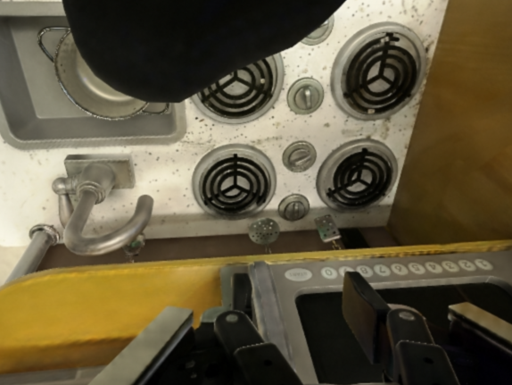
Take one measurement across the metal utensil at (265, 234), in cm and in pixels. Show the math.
True size: about 4.5 cm
Endpoints: (249, 228), (276, 239)
Apparent size = sqrt((276 - 249)^2 + (239 - 228)^2) = 29 px
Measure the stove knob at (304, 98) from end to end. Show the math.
True size: about 3.4 cm
Endpoints: (297, 106), (315, 88)
Apparent size = sqrt((315 - 297)^2 + (106 - 88)^2) = 25 px
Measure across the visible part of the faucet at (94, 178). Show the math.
True size: about 8.4 cm
Endpoints: (72, 179), (134, 177)
Apparent size = sqrt((134 - 72)^2 + (179 - 177)^2) = 62 px
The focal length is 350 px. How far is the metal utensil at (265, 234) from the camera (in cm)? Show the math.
Distance from the camera = focal length * true size / apparent size = 350 * 4.5 / 29 = 54.3 cm
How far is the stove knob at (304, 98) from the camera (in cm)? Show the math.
Distance from the camera = focal length * true size / apparent size = 350 * 3.4 / 25 = 47.6 cm
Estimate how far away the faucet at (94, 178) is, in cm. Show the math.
Distance from the camera = focal length * true size / apparent size = 350 * 8.4 / 62 = 47.4 cm
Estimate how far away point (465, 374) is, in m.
0.111
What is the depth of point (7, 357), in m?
0.353
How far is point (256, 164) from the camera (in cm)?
53.5
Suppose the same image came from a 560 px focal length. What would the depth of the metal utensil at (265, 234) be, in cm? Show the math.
Distance from the camera = focal length * true size / apparent size = 560 * 4.5 / 29 = 86.9 cm
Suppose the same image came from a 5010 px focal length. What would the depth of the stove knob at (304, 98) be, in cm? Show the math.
Distance from the camera = focal length * true size / apparent size = 5010 * 3.4 / 25 = 681.4 cm
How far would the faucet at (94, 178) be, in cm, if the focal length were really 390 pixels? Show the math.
Distance from the camera = focal length * true size / apparent size = 390 * 8.4 / 62 = 52.8 cm
